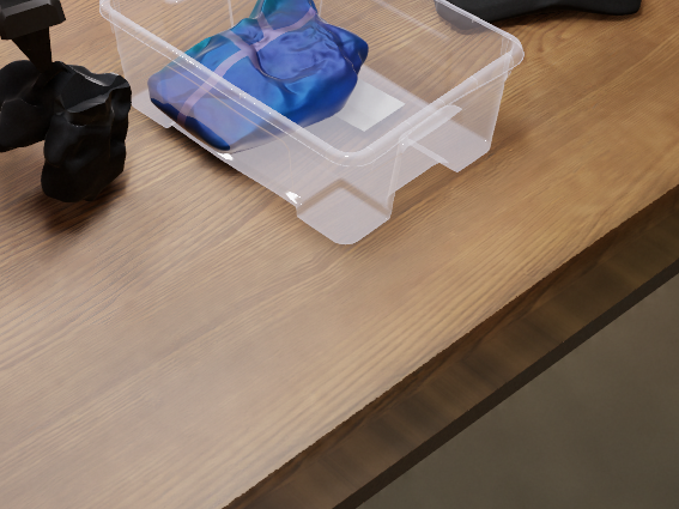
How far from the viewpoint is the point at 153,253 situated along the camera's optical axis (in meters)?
1.688

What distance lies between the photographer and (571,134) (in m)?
1.839

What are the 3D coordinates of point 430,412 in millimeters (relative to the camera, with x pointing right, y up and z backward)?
(84, -146, -1538)

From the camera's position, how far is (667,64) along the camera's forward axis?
1937 millimetres

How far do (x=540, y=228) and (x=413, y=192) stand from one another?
14.0 cm

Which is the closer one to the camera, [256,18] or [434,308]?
[434,308]

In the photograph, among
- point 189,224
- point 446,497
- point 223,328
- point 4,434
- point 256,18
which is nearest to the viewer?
point 4,434

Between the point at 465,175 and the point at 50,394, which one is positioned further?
the point at 465,175

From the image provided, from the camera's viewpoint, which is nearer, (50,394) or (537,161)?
(50,394)

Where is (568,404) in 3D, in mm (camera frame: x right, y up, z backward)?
(352, -230, -2566)

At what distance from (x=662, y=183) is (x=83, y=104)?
619 millimetres

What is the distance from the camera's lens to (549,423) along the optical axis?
253.7 cm

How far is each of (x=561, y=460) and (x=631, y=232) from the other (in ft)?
2.720

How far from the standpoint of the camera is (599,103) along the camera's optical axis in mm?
1880

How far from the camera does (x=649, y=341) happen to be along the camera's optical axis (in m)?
2.666

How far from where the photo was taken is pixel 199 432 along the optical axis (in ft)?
4.970

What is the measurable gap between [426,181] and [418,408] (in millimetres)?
324

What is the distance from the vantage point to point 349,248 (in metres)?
1.698

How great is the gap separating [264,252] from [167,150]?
0.638 ft

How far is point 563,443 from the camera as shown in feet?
8.227

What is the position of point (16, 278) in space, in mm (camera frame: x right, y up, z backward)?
(-323, -24, -1657)

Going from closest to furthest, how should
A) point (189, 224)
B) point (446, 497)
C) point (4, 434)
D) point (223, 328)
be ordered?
1. point (4, 434)
2. point (223, 328)
3. point (189, 224)
4. point (446, 497)

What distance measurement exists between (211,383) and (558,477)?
1.026 metres
